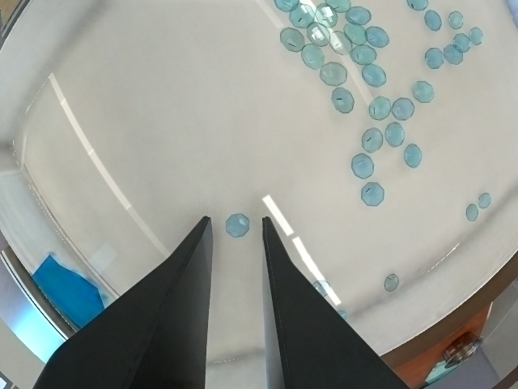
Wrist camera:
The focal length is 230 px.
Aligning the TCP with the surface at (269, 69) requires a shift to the right.
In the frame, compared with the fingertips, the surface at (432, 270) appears lower.
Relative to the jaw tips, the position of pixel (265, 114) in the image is higher.
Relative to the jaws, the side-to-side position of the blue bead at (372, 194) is 5.7 cm right.
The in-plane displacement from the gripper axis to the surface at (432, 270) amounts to 12.0 cm right and 4.1 cm down.
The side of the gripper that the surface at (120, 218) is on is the left.
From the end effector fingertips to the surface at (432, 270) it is 12.7 cm.
